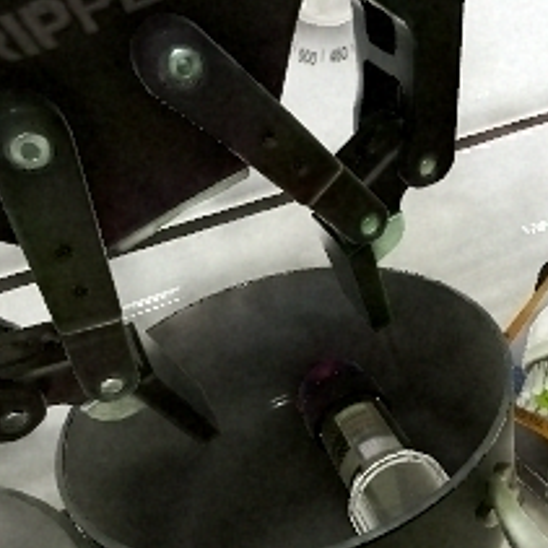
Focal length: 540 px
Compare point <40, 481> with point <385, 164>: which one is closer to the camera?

point <385, 164>

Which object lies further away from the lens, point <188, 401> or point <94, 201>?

point <188, 401>

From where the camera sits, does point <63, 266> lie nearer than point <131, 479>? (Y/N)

Y

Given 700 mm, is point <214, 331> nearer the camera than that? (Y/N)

Y

